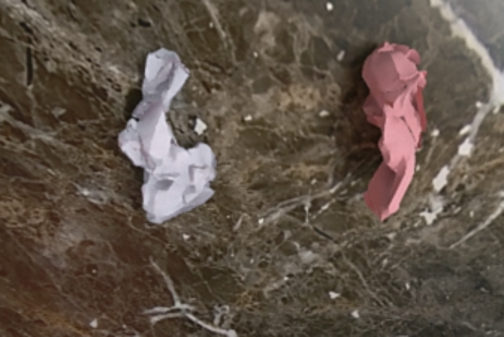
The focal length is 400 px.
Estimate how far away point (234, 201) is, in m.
0.225
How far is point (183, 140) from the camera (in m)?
0.201
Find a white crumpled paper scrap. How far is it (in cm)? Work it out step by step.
Pixel: (151, 143)
Edge pixels: (144, 79), (185, 210)
Span in the image = sqrt((185 - 144)**2 + (210 - 79)**2) = 137 px
Real span ~ 6.5 cm
Distance = focal length * real span / span in the image = 400 * 6.5 / 137 = 19.0 cm
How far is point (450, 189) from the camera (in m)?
0.231
